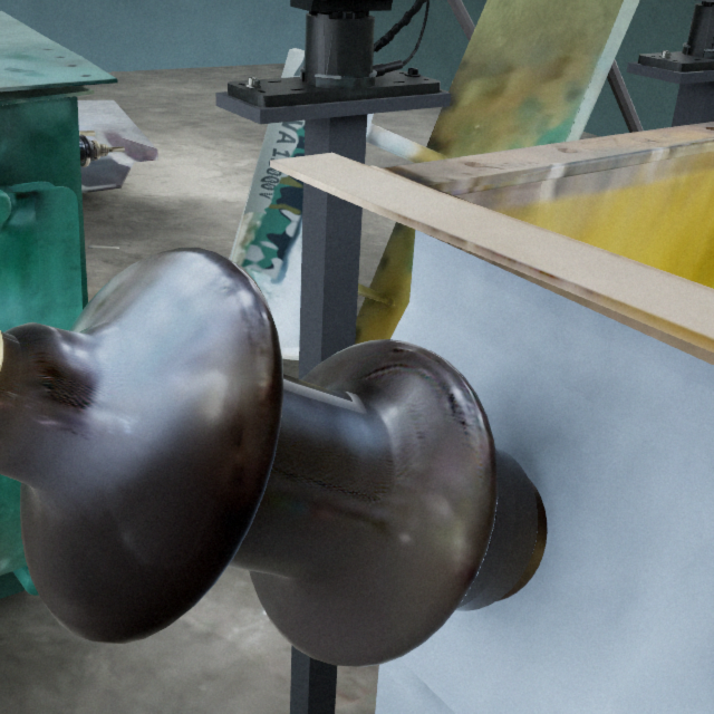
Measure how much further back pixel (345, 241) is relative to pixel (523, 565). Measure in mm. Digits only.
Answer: 517
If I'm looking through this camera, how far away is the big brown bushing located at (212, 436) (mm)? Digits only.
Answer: 262
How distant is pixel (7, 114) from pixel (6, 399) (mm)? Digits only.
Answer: 1072
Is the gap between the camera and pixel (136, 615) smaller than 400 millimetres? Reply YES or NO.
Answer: YES
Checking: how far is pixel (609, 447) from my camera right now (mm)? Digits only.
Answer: 406
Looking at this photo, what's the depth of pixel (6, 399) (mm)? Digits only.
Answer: 261
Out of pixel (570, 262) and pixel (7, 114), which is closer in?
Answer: pixel (570, 262)
